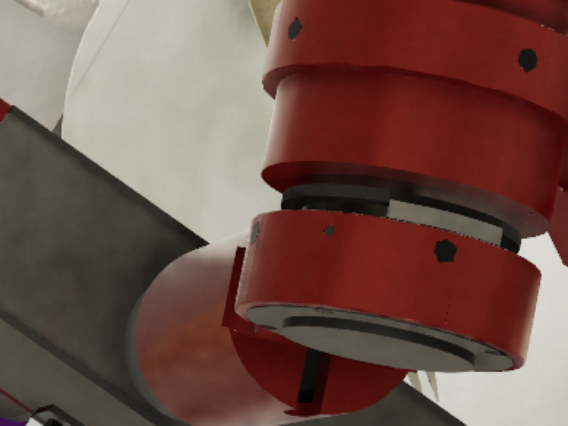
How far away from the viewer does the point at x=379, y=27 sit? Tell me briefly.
Maybe 53.0 cm.
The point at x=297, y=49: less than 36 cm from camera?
no
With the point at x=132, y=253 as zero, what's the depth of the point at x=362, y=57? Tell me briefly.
About -14.1 cm.
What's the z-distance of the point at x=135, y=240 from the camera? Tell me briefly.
Roughly 67.2 cm.
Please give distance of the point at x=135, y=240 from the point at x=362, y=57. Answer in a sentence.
They're about 15.4 cm apart.
